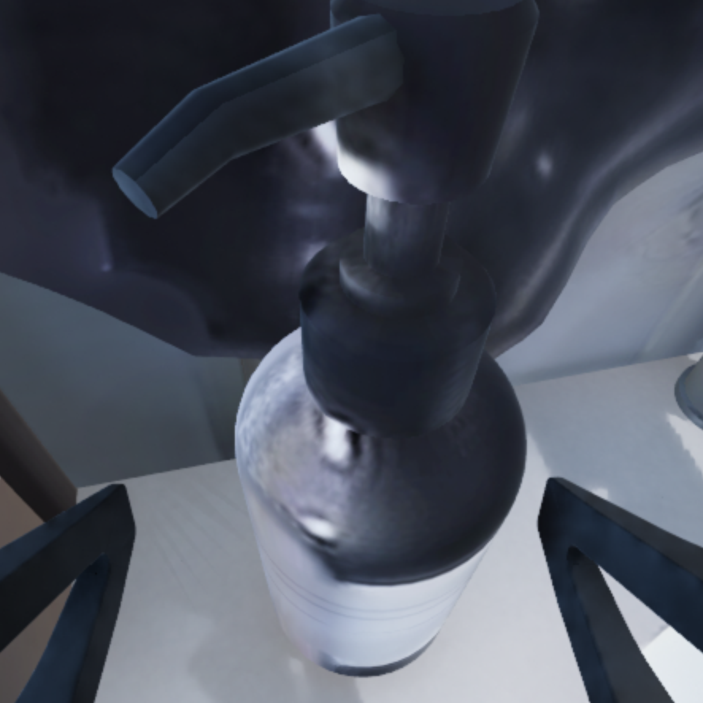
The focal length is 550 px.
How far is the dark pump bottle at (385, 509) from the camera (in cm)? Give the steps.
True size ≈ 4.8 cm
Opposite edges: (244, 492), (502, 523)
Size in pixels = √((502 − 244)² + (523 − 492)²) = 260 px
Distance from the camera = focal length × true size / size in pixels = 550 × 4.8 / 260 = 10.2 cm
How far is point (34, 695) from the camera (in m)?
0.09
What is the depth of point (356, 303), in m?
0.08
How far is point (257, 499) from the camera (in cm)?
10.3
